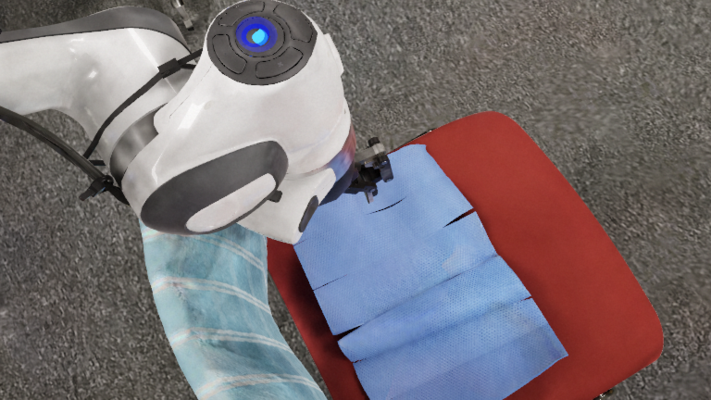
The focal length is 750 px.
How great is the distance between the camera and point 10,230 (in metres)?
1.648

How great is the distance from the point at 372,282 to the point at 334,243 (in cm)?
7.4

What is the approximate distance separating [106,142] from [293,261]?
58.7 cm

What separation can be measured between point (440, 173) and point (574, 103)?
2.175 feet

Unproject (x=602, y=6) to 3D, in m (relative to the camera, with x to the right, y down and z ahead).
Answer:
(0.557, -0.436, 1.691)

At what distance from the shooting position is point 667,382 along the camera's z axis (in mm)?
1363

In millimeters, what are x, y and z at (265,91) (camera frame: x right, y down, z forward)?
(-57, -68, 471)

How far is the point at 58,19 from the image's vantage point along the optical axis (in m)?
1.864

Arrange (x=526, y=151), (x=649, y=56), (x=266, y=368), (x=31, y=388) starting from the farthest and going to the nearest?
(x=649, y=56), (x=31, y=388), (x=526, y=151), (x=266, y=368)

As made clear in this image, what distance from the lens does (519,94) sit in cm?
162.9

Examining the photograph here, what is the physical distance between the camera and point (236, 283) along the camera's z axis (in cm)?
82.2

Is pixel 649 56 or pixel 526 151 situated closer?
pixel 526 151

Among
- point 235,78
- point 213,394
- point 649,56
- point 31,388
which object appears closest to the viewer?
point 235,78

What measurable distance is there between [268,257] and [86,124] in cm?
57.5

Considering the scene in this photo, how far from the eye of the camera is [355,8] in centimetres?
177.0

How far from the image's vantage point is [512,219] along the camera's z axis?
1.040 metres

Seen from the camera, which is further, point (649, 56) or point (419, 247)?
point (649, 56)

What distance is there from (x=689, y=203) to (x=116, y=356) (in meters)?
1.186

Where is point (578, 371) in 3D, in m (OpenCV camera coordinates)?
(0.281, 0.216, 0.944)

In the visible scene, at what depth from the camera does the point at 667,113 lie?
1570 millimetres

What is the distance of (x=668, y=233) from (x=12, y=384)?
1.342m

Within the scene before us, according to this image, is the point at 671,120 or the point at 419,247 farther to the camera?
the point at 671,120

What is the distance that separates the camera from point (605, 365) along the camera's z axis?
944 mm
